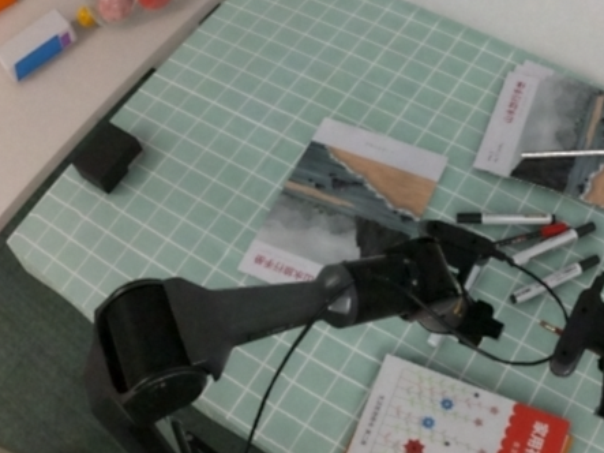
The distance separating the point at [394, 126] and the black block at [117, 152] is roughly 43 cm.
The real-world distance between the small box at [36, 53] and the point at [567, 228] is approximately 96 cm.
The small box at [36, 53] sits 124 cm from the camera.
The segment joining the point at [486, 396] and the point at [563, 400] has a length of 11 cm.
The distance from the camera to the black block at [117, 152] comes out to 110 cm.
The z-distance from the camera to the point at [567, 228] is 98 cm.
